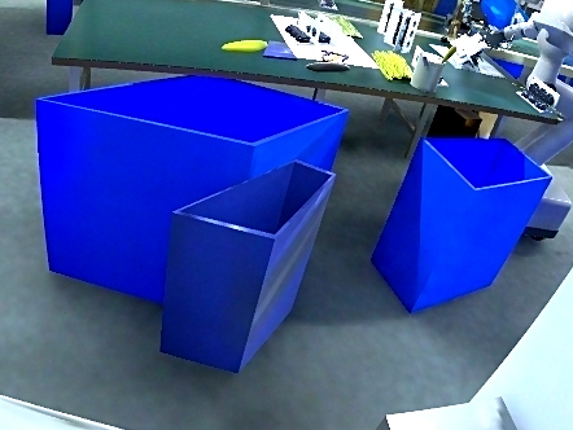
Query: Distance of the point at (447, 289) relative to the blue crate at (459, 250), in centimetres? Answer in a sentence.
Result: The point at (447, 289) lies at a distance from the blue crate at (459, 250) of about 24 cm.
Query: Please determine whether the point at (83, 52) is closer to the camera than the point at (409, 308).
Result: yes
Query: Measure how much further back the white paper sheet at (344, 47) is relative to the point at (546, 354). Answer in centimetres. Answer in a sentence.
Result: The offset in depth of the white paper sheet at (344, 47) relative to the point at (546, 354) is 110 cm.
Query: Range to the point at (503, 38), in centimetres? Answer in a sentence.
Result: The point at (503, 38) appears at a camera distance of 175 cm.
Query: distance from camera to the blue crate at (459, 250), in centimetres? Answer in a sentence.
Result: From the viewpoint of this photo, the blue crate at (459, 250) is 180 cm away.
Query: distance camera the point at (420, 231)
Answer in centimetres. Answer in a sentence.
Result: In camera coordinates, the point at (420, 231) has a depth of 184 cm.
